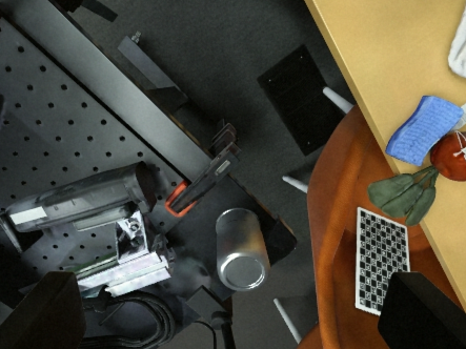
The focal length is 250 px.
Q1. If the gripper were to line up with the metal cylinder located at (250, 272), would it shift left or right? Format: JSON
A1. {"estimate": "right"}

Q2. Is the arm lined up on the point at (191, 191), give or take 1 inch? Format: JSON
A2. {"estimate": false}

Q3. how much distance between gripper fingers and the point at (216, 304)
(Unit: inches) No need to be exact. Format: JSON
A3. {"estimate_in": 13}

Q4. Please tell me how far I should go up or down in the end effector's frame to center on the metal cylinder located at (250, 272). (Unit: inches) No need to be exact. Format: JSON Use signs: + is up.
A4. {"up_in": -5}

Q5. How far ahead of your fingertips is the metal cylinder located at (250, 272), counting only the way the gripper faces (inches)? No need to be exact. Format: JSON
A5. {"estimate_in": 5}

